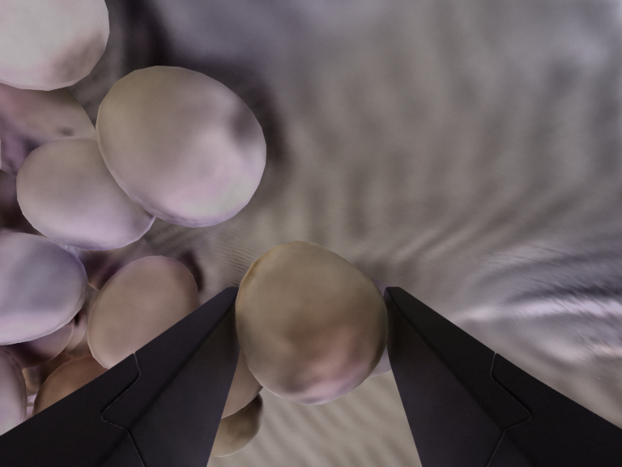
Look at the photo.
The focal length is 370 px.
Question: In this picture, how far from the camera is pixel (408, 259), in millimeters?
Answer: Approximately 134 mm.

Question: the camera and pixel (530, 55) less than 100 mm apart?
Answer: yes

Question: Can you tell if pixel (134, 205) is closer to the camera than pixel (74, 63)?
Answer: no

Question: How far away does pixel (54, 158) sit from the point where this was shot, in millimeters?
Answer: About 87 mm from the camera.

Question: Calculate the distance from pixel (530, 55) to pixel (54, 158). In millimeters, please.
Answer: That's roughly 105 mm.

